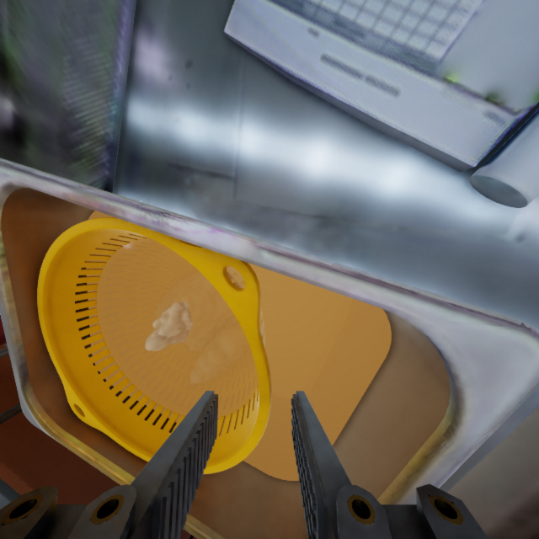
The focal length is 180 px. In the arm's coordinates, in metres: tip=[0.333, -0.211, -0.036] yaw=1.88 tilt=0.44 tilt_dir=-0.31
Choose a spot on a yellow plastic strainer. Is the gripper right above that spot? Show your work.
Yellow plastic strainer: at (56, 275)
Where the gripper would land: (263, 389)
Offset right in the image ≈ -0.194 m
Offset up in the image ≈ 0.060 m
Image right, in the arm's axes = (cos(yaw), sin(yaw)) = (cos(1.88), sin(1.88)) = (-0.304, 0.953)
Image up, in the arm's axes = (-sin(yaw), cos(yaw)) = (-0.953, -0.304)
Move = offset right × image right + offset up × image up = -0.194 × (-0.304, 0.953) + 0.060 × (-0.953, -0.304) = (0.002, -0.203) m
Target = tip + move = (0.333, -0.211) + (0.002, -0.203) = (0.335, -0.414) m
Distance to move = √(0.002² + (-0.203)²) = 0.203 m
Lined up (within 0.02 m)? 0.203 ≥ 0.02, so no
